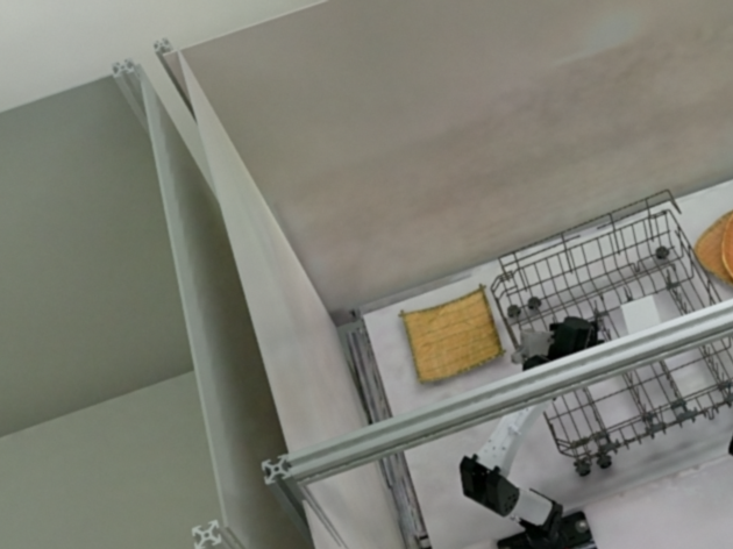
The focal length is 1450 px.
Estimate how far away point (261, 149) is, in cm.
307.2
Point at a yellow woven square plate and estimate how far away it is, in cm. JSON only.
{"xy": [457, 339], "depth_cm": 345.1}
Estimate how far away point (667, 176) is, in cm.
355.3
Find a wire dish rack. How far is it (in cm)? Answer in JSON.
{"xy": [512, 313], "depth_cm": 343.5}
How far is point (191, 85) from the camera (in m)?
2.77
